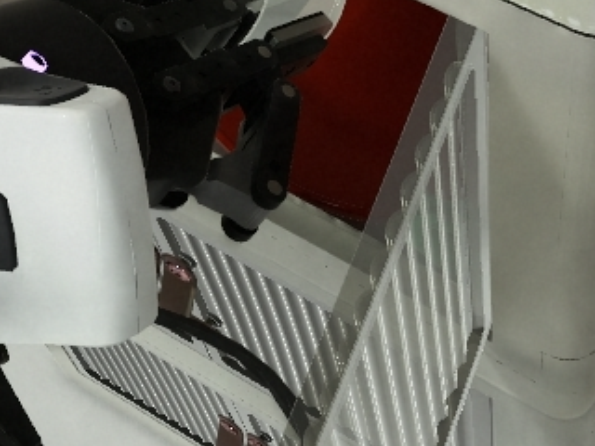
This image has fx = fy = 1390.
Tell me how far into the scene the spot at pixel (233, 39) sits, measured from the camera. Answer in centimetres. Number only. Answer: 51.0
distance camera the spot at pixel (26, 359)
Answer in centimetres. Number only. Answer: 120.4
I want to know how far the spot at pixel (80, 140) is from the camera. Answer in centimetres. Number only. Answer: 32.9
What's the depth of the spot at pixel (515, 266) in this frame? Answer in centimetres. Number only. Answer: 46.5
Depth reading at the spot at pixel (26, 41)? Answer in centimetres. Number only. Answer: 39.5
